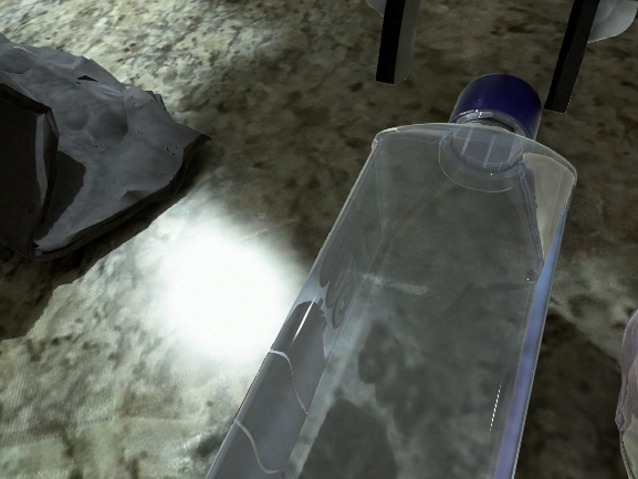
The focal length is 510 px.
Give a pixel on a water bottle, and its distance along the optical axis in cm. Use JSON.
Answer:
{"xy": [452, 313], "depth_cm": 11.2}

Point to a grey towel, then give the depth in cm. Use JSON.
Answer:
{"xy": [98, 146], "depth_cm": 24.5}

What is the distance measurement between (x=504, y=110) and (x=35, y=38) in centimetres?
31.7

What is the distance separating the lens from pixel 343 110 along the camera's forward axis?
252 millimetres

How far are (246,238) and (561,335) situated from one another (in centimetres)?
12.4

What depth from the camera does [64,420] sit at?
17.6 cm

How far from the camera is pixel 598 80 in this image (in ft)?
0.78

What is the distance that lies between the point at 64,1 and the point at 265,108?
8.44 inches

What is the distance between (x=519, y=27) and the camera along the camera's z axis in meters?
0.27

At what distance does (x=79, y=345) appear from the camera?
0.19m

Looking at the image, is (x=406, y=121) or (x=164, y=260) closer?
(x=164, y=260)

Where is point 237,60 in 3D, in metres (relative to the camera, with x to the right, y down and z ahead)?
(-0.046, -0.102, 0.293)

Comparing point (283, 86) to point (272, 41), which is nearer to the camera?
point (283, 86)

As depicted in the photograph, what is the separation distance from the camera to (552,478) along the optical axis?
0.461 ft

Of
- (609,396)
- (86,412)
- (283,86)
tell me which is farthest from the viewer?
(283,86)

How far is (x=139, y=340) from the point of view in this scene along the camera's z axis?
0.19m

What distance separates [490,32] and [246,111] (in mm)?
138

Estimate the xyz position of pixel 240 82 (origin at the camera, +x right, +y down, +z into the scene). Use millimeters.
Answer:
(-42, -85, 280)

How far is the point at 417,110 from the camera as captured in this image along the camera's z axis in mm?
244
